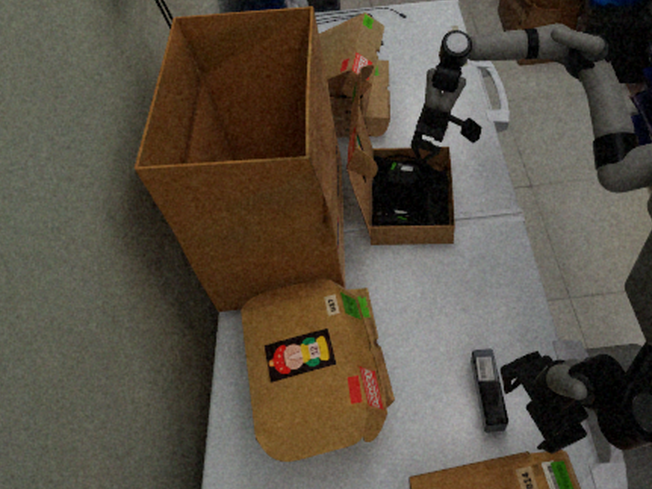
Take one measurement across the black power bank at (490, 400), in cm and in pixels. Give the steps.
Actual size ≈ 15.8 cm
Edge pixels: (481, 349), (497, 431)
Apparent size = √((497 − 481)² + (431 − 349)²) = 84 px
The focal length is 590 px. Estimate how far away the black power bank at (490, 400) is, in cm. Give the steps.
Distance from the camera = focal length × actual size ÷ apparent size = 590 × 15.8 ÷ 84 = 111.0 cm
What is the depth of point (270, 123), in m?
1.511
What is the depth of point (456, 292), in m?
1.350
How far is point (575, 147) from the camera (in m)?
2.825
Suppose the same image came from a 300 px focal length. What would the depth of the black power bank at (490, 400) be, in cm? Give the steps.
Distance from the camera = focal length × actual size ÷ apparent size = 300 × 15.8 ÷ 84 = 56.4 cm
